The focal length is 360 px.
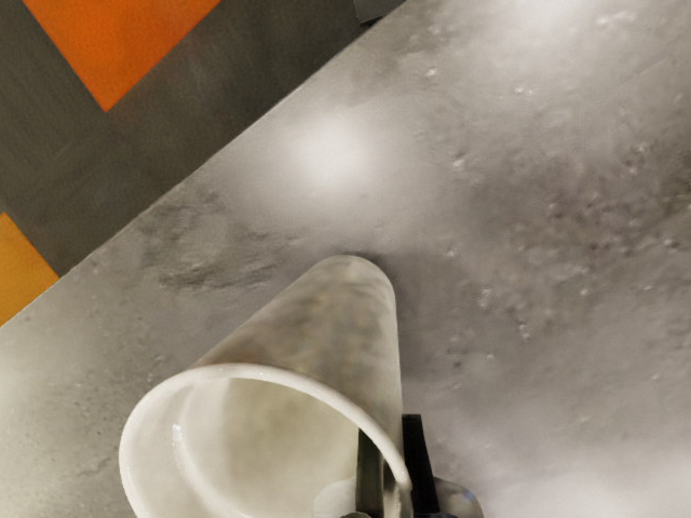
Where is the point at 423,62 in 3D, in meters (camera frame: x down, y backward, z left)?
(-0.114, -0.205, -0.046)

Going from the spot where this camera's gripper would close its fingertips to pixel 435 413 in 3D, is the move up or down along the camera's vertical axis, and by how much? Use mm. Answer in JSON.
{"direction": "down", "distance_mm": 53}

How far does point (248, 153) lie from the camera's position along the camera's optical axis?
24.2cm

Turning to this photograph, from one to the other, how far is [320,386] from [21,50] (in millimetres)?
1827

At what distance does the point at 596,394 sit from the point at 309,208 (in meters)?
0.235

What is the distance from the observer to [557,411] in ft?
0.806

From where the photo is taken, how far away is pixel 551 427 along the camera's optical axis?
25.0cm

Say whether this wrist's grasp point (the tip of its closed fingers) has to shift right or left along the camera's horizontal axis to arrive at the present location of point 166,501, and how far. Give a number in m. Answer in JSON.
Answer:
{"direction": "left", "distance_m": 0.077}

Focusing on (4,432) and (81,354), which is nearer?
(81,354)

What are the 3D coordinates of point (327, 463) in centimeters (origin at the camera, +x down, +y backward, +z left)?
(8.8, -15.5, 0.7)

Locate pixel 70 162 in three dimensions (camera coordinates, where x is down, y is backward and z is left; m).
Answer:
(-0.360, -1.404, 1.019)

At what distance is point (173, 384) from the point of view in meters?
0.100

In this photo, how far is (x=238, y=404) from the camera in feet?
0.521

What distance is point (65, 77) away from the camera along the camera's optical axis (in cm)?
131.5

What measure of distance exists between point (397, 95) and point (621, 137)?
5.11 inches

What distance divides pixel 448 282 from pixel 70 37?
63.94 inches

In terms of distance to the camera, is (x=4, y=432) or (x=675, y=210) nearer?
(x=675, y=210)

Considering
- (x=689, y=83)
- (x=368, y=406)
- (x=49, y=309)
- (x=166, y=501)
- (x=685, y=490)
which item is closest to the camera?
(x=368, y=406)

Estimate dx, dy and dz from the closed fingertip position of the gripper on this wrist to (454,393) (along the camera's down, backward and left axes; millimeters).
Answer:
(34, -129, -64)

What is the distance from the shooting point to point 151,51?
4.022ft

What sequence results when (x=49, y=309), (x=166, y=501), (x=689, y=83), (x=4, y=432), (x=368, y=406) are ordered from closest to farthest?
1. (x=368, y=406)
2. (x=166, y=501)
3. (x=689, y=83)
4. (x=49, y=309)
5. (x=4, y=432)

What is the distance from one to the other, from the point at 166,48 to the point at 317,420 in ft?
4.621

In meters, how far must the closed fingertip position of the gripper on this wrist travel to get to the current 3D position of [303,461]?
0.051

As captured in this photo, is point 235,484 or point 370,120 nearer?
point 235,484

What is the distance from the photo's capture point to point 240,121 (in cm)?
122.8

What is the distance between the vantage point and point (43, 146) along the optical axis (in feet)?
4.622

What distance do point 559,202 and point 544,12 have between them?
10.4cm
